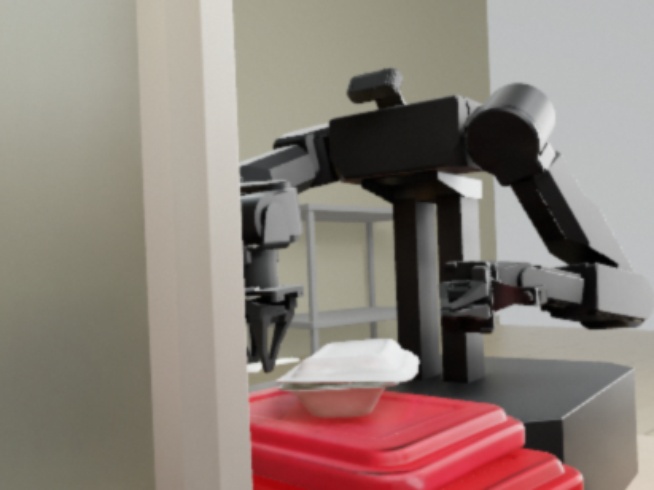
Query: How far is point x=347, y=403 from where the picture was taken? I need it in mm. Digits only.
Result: 663
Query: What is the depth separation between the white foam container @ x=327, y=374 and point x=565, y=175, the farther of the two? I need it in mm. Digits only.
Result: 452
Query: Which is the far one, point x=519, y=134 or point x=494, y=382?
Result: point x=494, y=382
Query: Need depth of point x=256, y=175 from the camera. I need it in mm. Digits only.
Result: 1153
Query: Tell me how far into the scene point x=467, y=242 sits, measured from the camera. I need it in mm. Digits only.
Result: 1254
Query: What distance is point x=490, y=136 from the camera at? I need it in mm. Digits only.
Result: 1070
